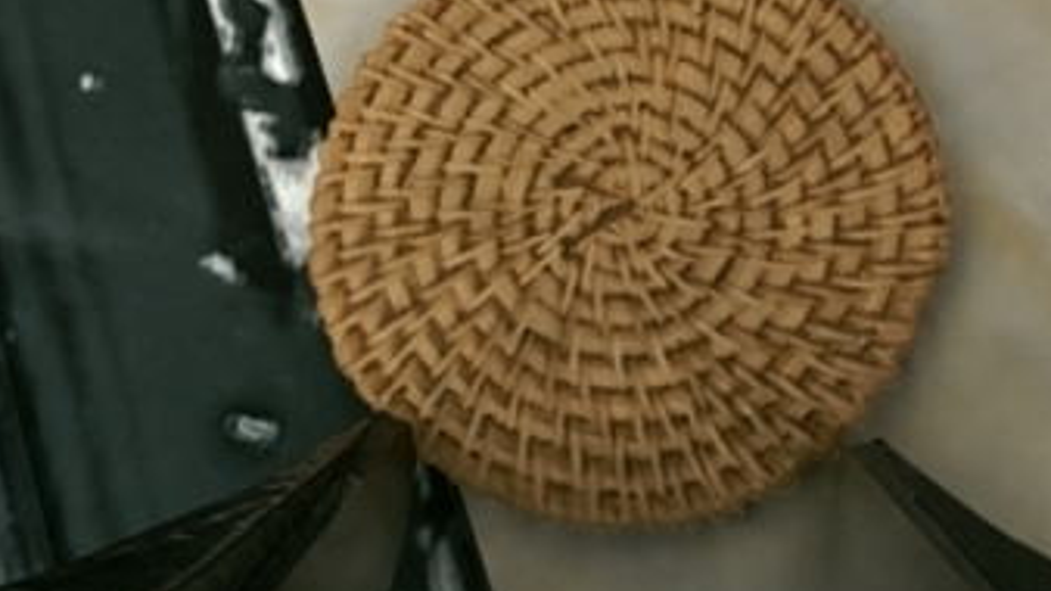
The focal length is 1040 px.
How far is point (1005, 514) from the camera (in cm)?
15.5
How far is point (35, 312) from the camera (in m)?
0.166
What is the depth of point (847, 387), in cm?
15.4
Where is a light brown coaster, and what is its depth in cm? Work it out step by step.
Pixel: (626, 328)
Edge pixels: (385, 30), (870, 418)
Apparent span = sqrt((870 - 385)^2 + (418 - 30)^2) = 621 px
Actual span ≈ 9.6 cm
Depth = focal length * actual span / apparent span = 1040 * 9.6 / 621 = 16.1 cm
